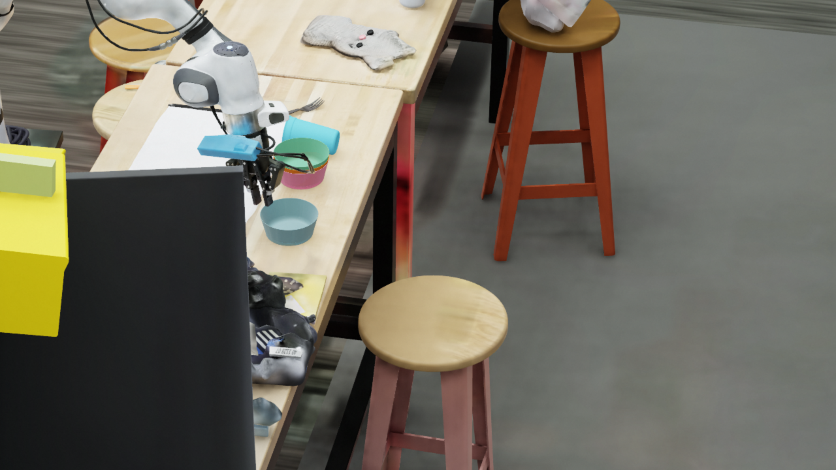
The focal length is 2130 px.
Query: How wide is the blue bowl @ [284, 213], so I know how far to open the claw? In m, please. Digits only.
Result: 0.11
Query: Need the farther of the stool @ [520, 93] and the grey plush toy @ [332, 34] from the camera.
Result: stool
